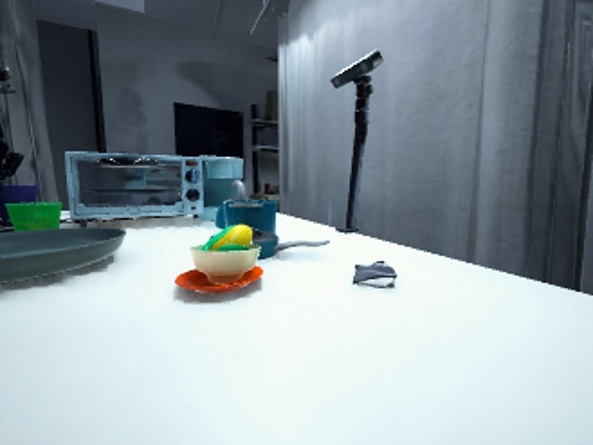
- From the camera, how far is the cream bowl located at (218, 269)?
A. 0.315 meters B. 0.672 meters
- A. 0.315 meters
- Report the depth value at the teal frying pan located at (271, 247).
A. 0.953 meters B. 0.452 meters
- B. 0.452 meters
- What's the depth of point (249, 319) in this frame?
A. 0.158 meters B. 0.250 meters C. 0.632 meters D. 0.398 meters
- B. 0.250 meters
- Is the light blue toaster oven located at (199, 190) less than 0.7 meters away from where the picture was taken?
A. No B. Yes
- A. No
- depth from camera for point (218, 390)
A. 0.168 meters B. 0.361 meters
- A. 0.168 meters
